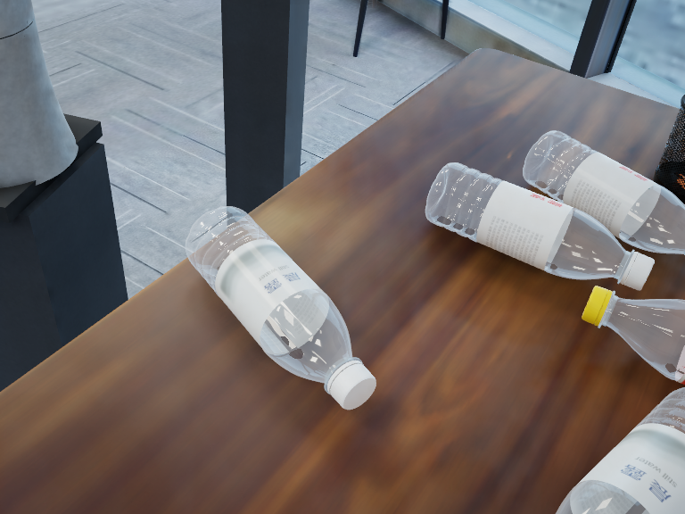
The water bottle near 566,244 is how far from the camera? -> about 608mm
Give me the range from the camera to point 7,269. -> about 708mm
From the camera's point of view, is point 249,36 or point 86,280 farther away? -> point 249,36
what is distance of point 252,205 to the camera -> about 1645mm
From this vantage point, how far off is point 58,176? -> about 703mm
